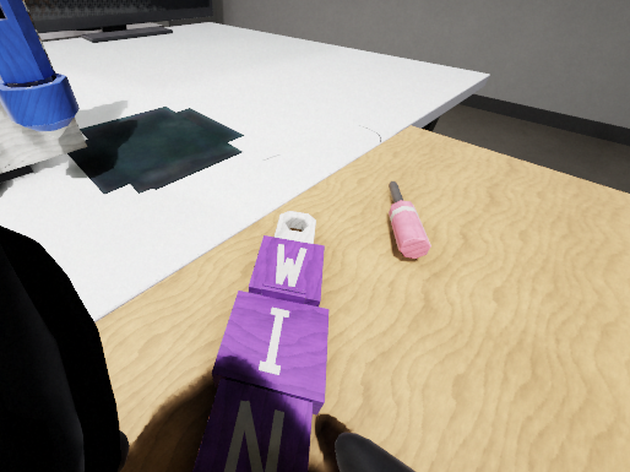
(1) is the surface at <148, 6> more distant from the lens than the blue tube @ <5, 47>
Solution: yes
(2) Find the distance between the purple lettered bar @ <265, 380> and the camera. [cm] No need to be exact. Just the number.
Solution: 10
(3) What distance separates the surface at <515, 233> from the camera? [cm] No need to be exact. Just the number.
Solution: 22
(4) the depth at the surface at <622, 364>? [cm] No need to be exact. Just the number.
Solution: 16
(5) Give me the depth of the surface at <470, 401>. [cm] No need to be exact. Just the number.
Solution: 13
